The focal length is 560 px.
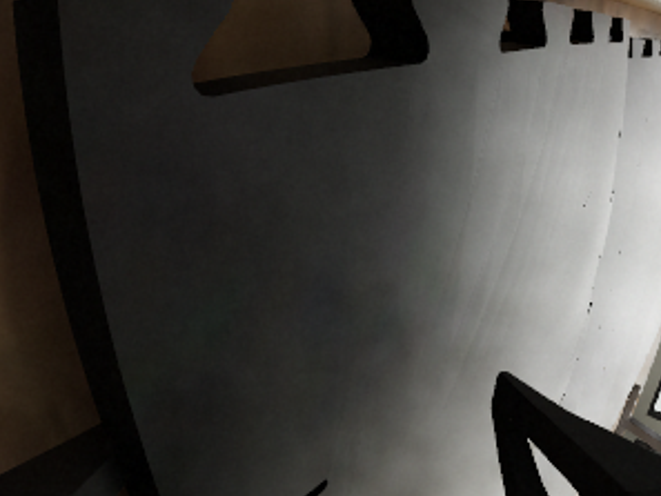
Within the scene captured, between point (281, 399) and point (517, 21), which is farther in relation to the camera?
point (517, 21)

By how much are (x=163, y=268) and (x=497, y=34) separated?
130mm

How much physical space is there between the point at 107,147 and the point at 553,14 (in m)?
0.215

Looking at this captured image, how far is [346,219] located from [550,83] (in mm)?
162

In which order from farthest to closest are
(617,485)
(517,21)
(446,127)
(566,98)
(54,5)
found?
1. (566,98)
2. (517,21)
3. (446,127)
4. (617,485)
5. (54,5)

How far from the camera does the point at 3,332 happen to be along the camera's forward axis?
12.4 centimetres

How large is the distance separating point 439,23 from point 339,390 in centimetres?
9.7

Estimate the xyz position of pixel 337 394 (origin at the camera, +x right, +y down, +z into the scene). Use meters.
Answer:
(0.002, 0.038, 0.140)

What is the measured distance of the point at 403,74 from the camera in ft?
0.405

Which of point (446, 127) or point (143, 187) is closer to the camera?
point (143, 187)

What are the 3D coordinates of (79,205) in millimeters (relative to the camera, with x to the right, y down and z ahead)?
(-37, -7, 77)

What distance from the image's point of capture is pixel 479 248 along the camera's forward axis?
193 millimetres

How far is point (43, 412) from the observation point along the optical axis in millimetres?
138

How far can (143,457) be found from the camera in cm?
9.8

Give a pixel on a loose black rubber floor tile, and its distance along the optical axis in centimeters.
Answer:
(254, 310), 10.9 centimeters

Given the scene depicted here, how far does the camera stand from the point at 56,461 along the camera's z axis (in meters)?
0.093

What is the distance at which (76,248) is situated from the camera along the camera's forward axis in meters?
0.082

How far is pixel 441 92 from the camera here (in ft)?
0.458
